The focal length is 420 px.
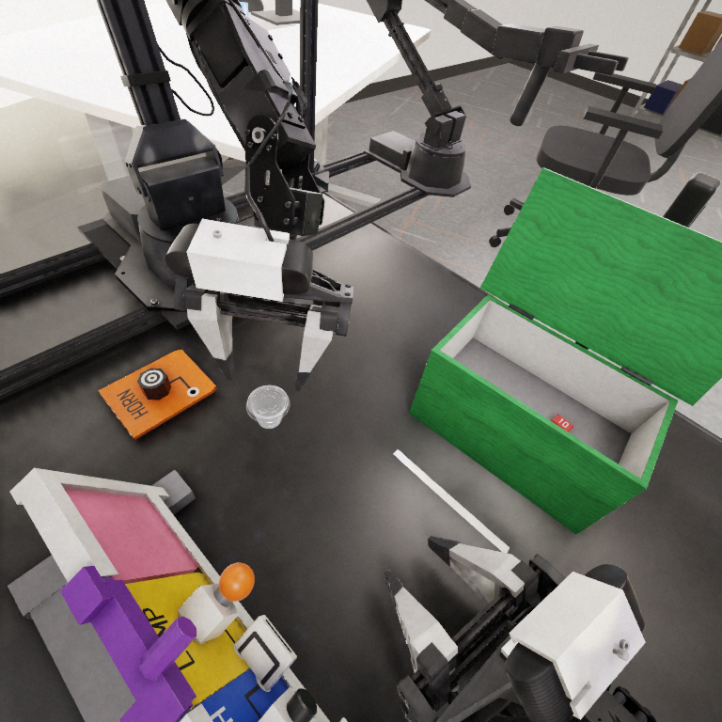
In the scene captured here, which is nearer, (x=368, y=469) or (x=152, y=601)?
(x=152, y=601)

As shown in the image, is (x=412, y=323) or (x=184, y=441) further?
(x=412, y=323)

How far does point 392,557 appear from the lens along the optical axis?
15.61 inches

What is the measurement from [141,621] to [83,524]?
0.243 feet

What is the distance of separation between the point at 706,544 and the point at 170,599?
51.6cm

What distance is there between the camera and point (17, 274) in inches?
21.97

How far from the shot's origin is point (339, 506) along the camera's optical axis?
42.2 centimetres

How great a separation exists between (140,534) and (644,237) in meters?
0.494

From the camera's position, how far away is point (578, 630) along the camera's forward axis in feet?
0.672

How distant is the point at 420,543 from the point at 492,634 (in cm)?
10.1

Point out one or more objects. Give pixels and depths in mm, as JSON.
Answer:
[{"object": "horn panel", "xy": [139, 399], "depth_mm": 466}, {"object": "box", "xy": [596, 250], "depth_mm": 410}]

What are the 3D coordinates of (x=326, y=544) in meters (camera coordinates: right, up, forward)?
(-0.033, -0.174, 0.397)

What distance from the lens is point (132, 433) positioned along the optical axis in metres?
0.438

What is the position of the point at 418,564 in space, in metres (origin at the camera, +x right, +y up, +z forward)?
(0.055, -0.192, 0.395)

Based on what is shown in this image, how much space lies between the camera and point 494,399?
1.305ft

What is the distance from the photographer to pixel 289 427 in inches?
18.66

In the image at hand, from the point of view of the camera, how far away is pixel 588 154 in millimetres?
1794

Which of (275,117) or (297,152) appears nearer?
(275,117)
